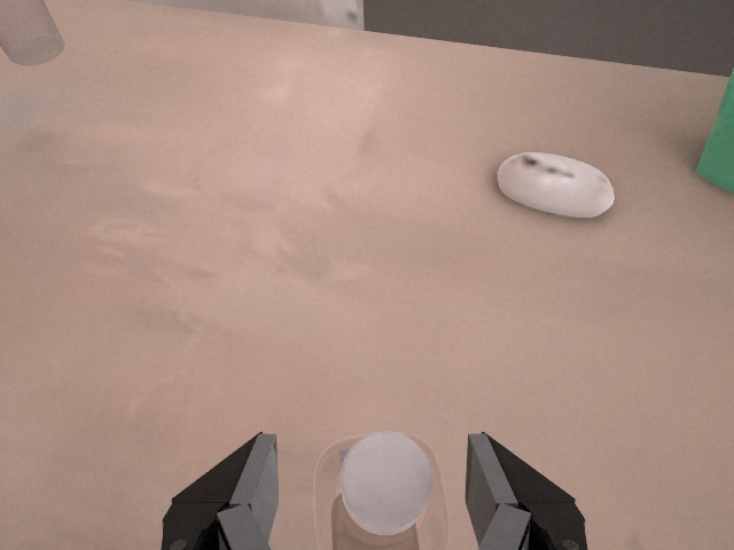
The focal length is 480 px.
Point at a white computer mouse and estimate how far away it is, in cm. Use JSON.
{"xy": [528, 188], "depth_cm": 49.4}
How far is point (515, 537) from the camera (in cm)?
11.8
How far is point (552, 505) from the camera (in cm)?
13.0
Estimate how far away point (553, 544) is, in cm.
11.7
